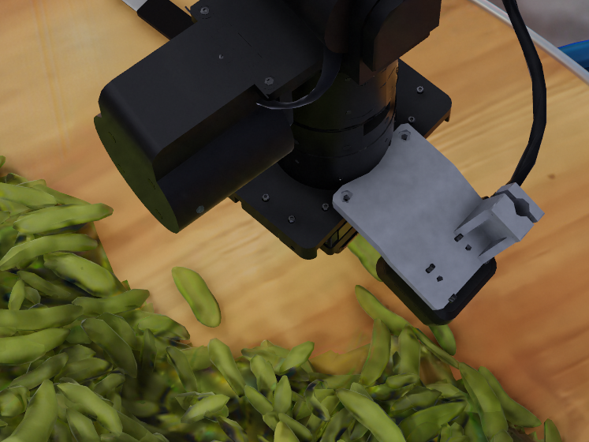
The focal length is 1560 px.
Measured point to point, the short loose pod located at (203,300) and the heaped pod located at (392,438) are 5.3 inches apart.
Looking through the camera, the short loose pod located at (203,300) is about 31.9 inches away.
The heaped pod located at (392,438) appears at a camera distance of 29.0 inches.
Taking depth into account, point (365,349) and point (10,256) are 7.4 inches apart.
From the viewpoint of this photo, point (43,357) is 29.2 inches away.
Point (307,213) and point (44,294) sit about 6.8 inches from each other.
